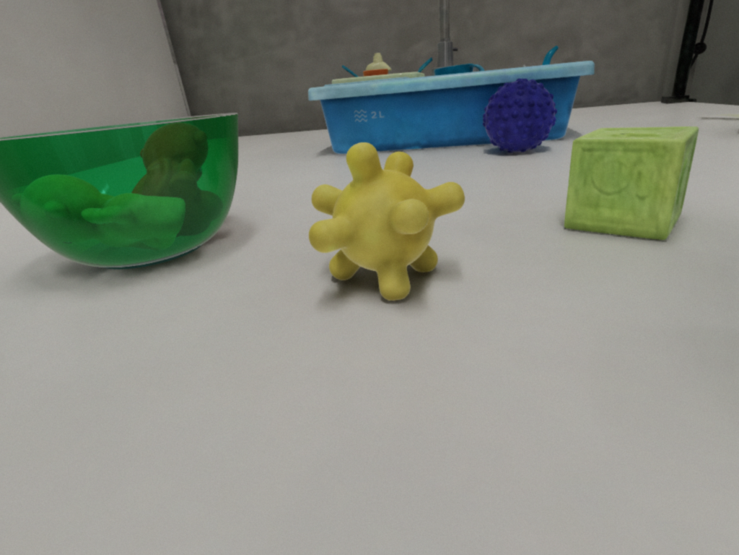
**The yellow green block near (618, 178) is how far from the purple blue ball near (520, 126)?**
~0.290 meters.

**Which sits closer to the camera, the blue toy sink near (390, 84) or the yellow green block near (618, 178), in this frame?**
The yellow green block.

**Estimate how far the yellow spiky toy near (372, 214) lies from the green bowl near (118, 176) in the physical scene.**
~0.135 meters.

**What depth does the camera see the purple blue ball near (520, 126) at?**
~0.497 meters.

